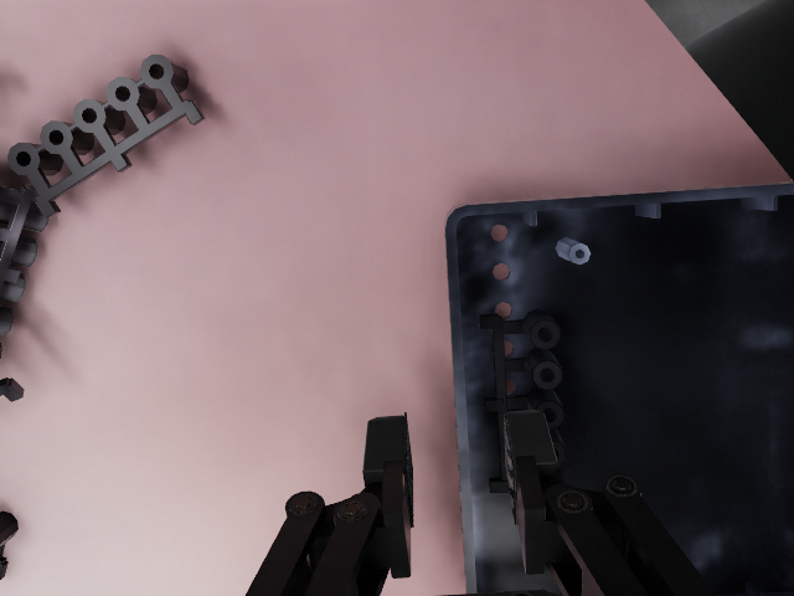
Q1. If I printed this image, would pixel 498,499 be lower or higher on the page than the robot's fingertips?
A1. Lower.

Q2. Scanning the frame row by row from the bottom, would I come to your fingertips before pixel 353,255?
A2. Yes.

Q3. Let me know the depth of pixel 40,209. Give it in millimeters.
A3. About 201 millimeters.

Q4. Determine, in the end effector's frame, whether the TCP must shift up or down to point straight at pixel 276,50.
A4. Up.

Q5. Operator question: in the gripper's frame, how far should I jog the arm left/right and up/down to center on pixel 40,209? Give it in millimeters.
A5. 102 millimeters left; 35 millimeters up.

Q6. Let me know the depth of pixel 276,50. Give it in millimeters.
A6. About 205 millimeters.

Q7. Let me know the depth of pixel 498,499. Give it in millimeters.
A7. About 216 millimeters.

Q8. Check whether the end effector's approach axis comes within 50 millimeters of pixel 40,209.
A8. no

